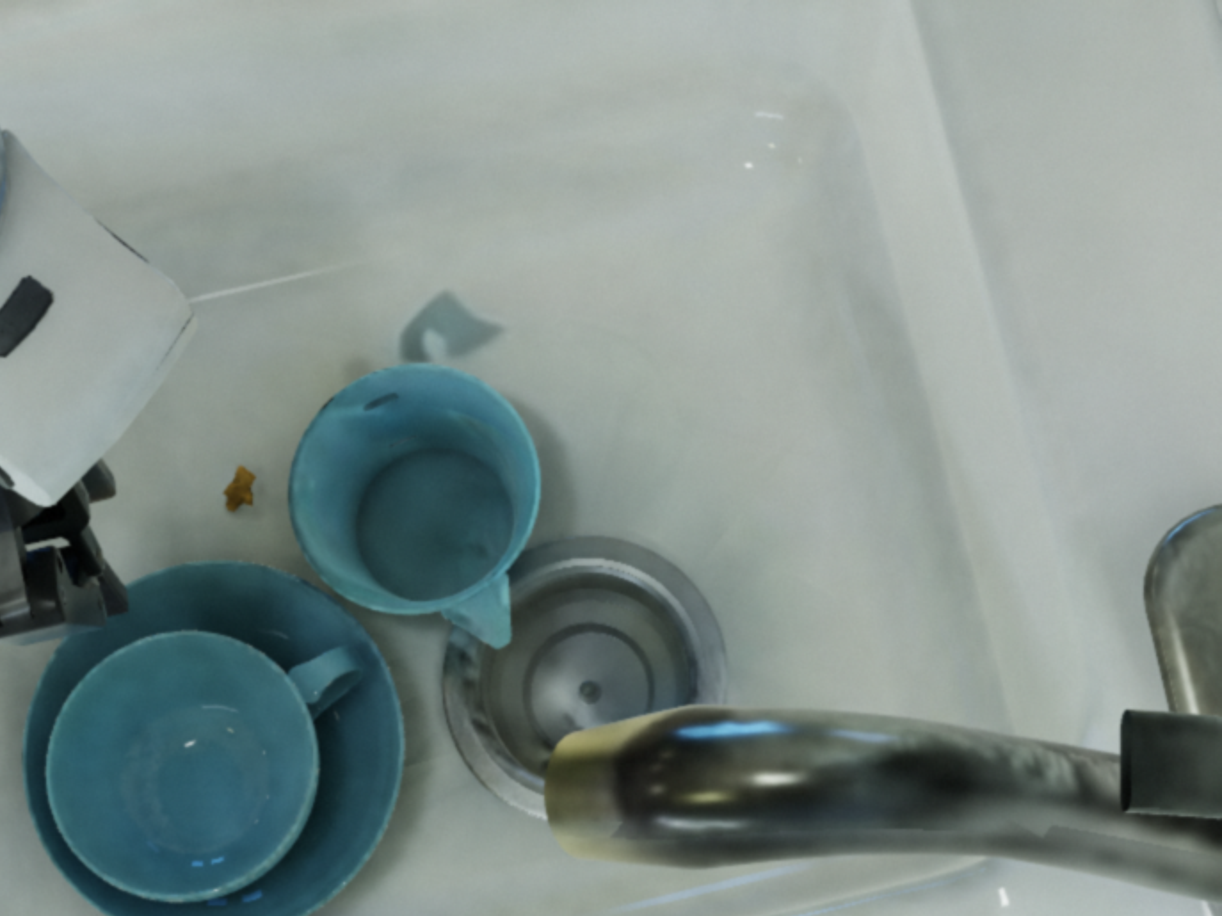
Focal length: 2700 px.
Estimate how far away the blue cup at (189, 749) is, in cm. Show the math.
Physical span ≈ 10.2 cm
Edge pixels: (132, 894), (234, 638)
Span in pixels = √((234 - 132)² + (894 - 638)²) = 276 px
Distance = focal length · physical span / span in pixels = 2700 · 10.2 / 276 = 99.8 cm
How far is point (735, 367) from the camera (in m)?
1.08
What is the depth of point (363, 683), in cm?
103.5
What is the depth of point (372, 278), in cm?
109.6
